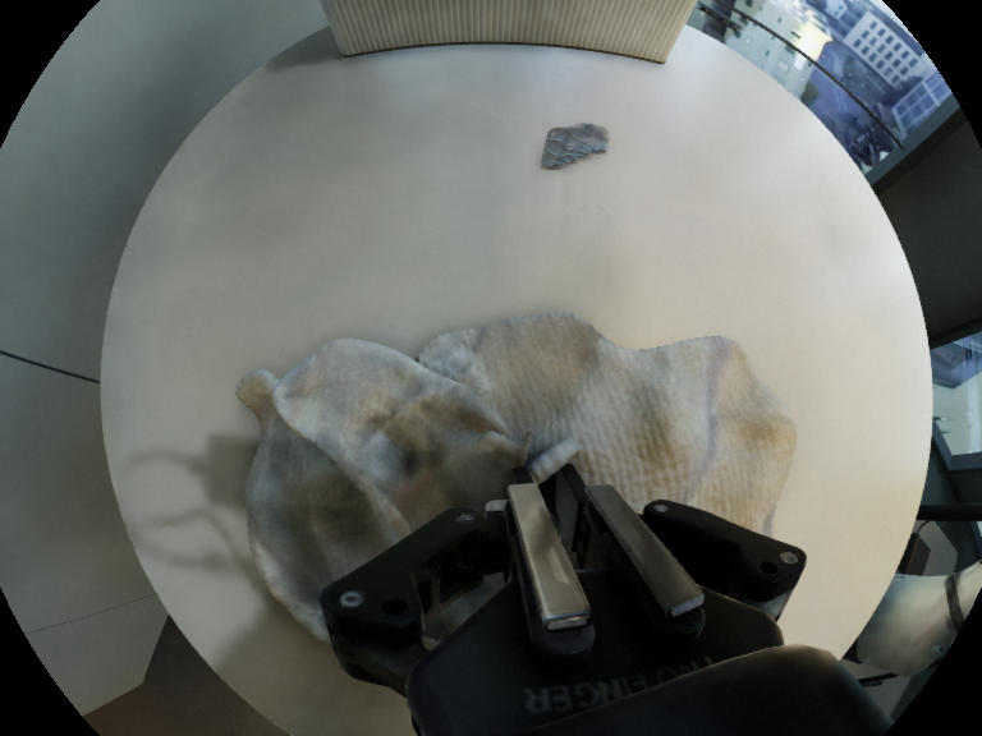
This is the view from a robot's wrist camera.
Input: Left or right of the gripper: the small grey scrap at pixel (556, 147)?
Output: Right
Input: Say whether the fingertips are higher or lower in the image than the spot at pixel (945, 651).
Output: Higher
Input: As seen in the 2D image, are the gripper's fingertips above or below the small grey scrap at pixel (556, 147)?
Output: Below
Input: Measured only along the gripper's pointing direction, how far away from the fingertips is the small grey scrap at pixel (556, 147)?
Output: 4.4 in
